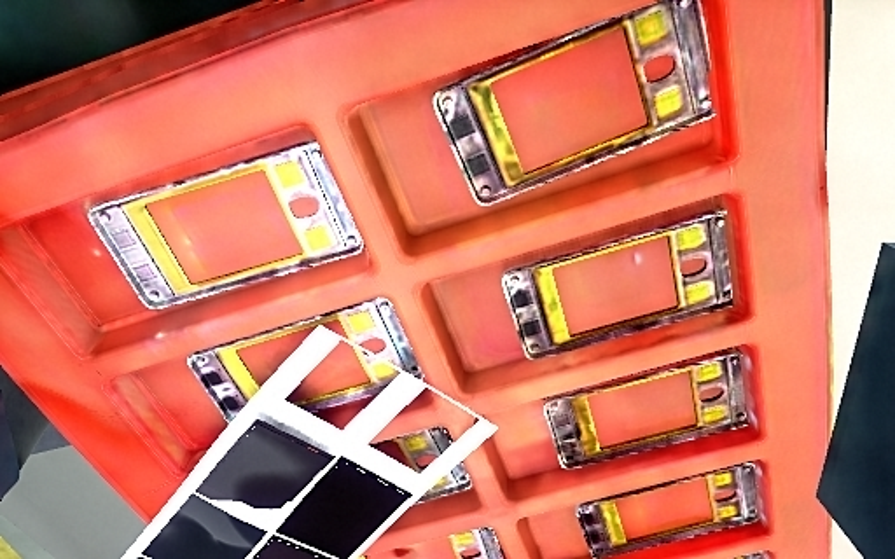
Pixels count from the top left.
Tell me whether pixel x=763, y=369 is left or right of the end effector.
right
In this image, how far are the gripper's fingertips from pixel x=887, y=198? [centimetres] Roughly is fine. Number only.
33
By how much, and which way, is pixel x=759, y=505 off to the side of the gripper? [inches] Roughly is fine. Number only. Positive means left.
-7
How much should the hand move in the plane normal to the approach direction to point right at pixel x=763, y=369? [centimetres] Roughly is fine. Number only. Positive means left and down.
-14, 11
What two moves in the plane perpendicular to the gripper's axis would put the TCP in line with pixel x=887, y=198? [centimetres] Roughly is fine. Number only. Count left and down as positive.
-21, 5
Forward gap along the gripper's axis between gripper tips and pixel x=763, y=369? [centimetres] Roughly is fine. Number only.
21
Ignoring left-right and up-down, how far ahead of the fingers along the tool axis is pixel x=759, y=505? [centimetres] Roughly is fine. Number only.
24
